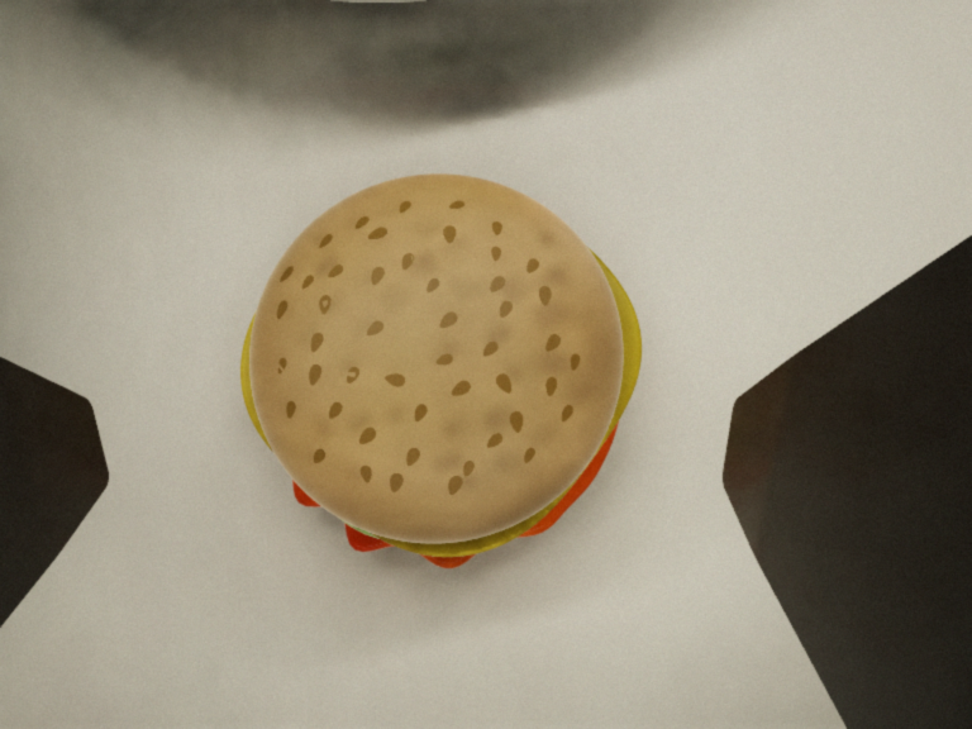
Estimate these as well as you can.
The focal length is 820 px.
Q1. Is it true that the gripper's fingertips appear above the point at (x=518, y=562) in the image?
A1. Yes.

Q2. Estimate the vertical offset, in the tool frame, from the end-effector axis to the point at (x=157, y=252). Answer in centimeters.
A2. Down: 1.3 cm.

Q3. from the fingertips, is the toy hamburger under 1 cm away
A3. No.

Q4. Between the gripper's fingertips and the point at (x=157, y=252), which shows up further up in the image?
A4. The point at (x=157, y=252).

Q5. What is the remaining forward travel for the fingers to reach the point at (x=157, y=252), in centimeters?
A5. 10.4 cm.

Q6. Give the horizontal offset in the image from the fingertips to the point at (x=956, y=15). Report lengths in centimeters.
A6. Right: 12.5 cm.

